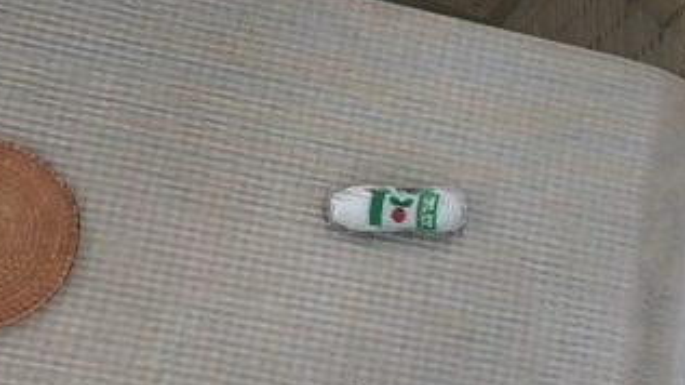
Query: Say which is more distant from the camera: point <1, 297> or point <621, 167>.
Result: Of point <1, 297> and point <621, 167>, the one with the larger depth is point <621, 167>.
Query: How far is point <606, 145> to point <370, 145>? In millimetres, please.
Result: The segment joining point <606, 145> and point <370, 145> has a length of 227 mm.
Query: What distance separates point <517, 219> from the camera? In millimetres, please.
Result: From the viewpoint of this photo, point <517, 219> is 1046 mm away.
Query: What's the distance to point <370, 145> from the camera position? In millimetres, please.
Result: The camera is separated from point <370, 145> by 1034 mm.
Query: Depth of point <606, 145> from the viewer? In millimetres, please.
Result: Point <606, 145> lies at roughly 1085 mm from the camera.
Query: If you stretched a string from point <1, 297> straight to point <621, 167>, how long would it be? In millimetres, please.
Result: As the crow flies, point <1, 297> to point <621, 167> is 570 mm.
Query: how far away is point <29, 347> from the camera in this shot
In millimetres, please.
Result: The estimated depth of point <29, 347> from the camera is 925 mm.
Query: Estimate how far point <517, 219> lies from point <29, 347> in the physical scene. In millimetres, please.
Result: The distance of point <29, 347> from point <517, 219> is about 441 mm.
